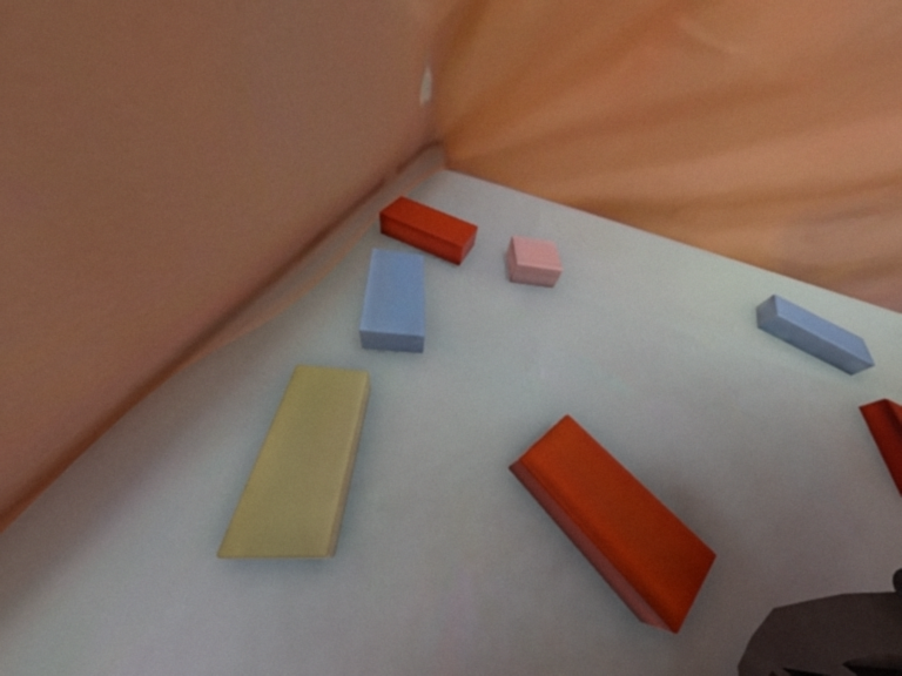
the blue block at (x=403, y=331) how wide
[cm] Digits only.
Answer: 2.8
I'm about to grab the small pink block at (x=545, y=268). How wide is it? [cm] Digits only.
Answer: 3.4
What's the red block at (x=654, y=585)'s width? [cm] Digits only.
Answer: 3.1
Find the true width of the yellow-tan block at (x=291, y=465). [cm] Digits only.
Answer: 2.9
